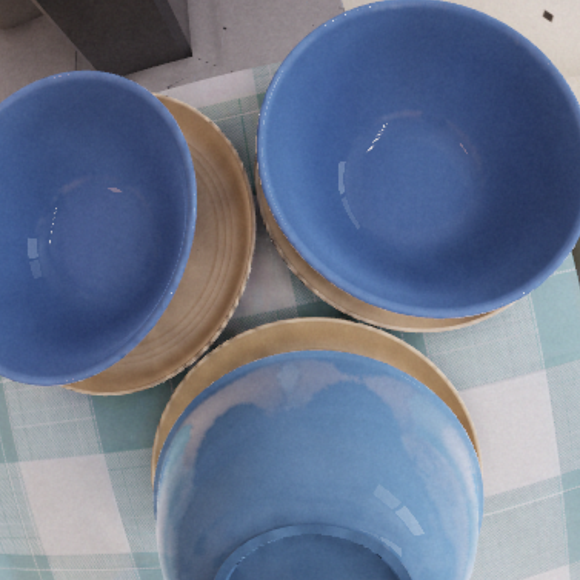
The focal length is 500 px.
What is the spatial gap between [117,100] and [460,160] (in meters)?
0.211

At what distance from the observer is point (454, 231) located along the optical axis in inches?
11.51

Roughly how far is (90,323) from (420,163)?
233mm

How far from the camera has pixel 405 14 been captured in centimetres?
23.4

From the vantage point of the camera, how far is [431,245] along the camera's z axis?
293mm

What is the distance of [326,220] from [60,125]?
0.175 metres

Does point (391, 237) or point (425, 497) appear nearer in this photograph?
point (425, 497)

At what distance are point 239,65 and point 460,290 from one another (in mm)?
416

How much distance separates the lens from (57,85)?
0.807 feet

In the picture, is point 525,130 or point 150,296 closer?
point 525,130

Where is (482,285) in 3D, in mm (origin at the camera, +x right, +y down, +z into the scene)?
(96, -2, 235)

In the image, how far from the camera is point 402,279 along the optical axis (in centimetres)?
26.7

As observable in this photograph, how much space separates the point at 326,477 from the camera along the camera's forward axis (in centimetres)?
15.6

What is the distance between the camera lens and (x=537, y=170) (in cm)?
25.2

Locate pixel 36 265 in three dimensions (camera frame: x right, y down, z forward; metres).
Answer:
(-0.172, -0.016, 0.307)

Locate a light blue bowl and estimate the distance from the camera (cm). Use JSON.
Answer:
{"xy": [334, 520], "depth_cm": 14.8}

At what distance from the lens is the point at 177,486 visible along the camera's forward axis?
18.1 centimetres

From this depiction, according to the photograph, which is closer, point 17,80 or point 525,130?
point 525,130
